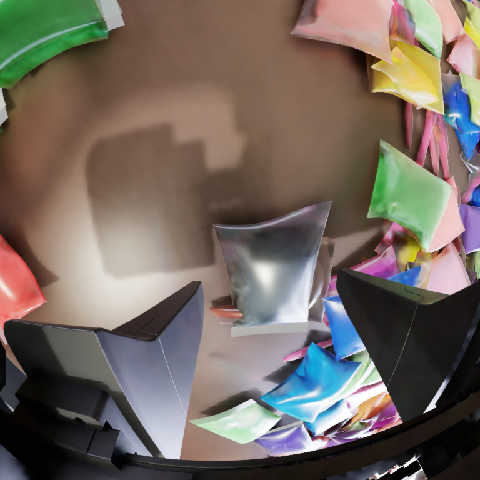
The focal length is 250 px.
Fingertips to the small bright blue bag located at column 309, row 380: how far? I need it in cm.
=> 8.8 cm
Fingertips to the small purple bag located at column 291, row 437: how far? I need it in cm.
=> 17.2 cm
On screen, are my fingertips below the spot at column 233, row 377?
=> no
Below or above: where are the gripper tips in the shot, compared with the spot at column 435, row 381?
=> above
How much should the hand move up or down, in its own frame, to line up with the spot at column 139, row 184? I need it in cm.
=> up 4.6 cm
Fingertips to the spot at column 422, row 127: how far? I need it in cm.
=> 16.2 cm
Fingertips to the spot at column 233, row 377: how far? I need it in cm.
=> 9.1 cm
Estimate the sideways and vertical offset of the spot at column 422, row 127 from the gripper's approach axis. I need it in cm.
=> right 12.3 cm and up 9.3 cm
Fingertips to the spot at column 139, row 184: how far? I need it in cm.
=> 7.8 cm
